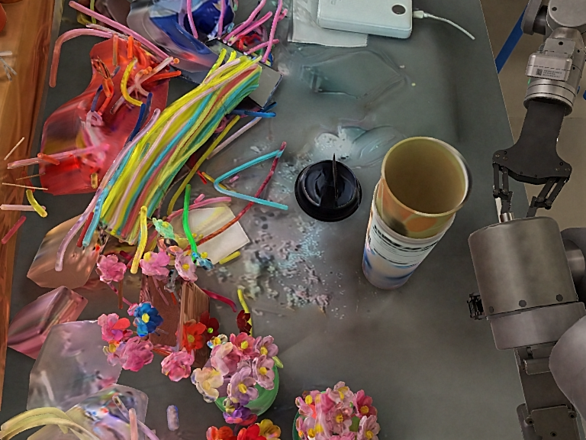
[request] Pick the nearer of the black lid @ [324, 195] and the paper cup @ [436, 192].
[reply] the paper cup
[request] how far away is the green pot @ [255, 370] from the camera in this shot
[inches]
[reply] ~22.6 in
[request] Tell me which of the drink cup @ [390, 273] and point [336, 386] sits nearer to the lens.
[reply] point [336, 386]
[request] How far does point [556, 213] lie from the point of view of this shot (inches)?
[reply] ~65.3 in
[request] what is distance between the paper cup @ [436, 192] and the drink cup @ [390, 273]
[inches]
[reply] ~4.4 in
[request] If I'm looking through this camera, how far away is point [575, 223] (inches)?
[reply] ~64.9 in
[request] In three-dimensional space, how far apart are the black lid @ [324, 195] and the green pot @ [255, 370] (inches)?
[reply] ~10.8 in
